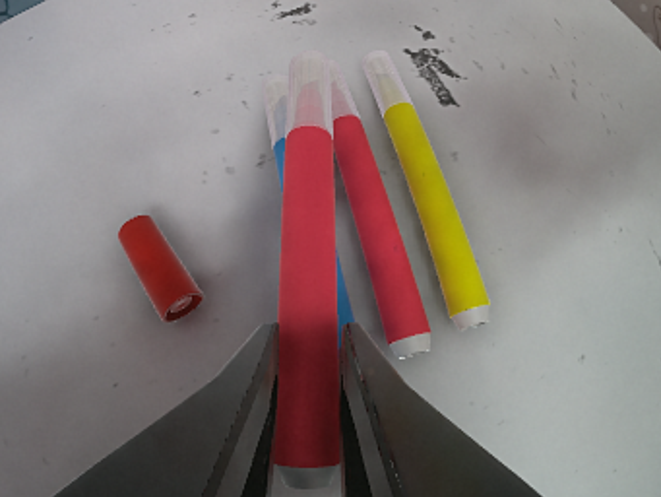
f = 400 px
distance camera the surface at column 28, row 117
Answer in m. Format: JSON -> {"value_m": 0.169}
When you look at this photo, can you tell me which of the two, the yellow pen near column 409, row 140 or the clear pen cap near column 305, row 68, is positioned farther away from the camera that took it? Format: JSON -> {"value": "yellow pen"}
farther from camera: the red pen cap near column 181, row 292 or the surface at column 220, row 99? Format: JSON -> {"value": "surface at column 220, row 99"}
